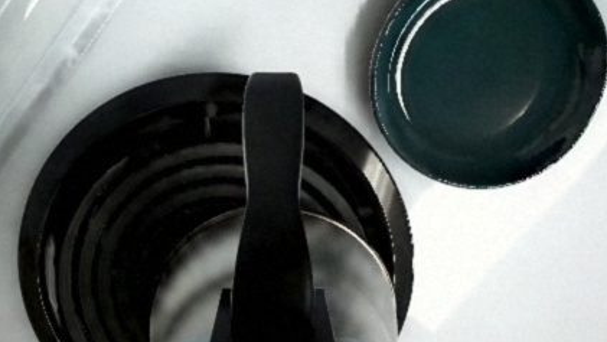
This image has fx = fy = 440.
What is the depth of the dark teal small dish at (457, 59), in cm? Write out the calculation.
True size ≈ 12.8 cm
Edges: (387, 18), (590, 119)
Size in pixels = sqrt((590 - 387)^2 + (119 - 18)^2) = 227 px
Depth = focal length * true size / size in pixels = 440 * 12.8 / 227 = 24.8 cm
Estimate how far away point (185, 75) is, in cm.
25.6
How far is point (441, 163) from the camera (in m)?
0.254
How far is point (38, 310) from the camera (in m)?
0.272
